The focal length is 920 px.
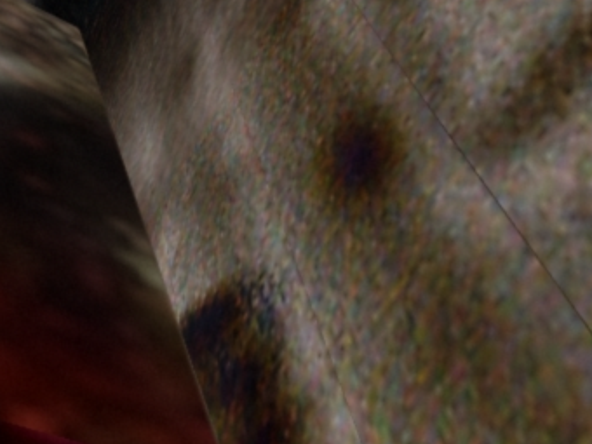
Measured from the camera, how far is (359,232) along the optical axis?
0.801ft

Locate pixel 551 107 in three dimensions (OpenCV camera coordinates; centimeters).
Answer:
(5.5, -2.4, 20.0)

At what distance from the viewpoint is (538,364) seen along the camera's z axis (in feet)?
0.570

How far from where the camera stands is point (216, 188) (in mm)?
338

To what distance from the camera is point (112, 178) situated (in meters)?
0.097

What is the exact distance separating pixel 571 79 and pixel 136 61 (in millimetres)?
337

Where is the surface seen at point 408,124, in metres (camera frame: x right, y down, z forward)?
(0.030, -0.026, 0.246)

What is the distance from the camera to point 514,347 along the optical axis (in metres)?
0.181

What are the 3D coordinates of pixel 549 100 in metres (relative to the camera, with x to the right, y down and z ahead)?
(0.055, -0.026, 0.201)

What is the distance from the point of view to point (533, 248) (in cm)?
18.7

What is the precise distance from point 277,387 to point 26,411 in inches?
7.84

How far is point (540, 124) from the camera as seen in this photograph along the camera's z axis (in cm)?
20.0

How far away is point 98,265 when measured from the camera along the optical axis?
77 mm

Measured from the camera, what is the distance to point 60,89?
4.56 inches
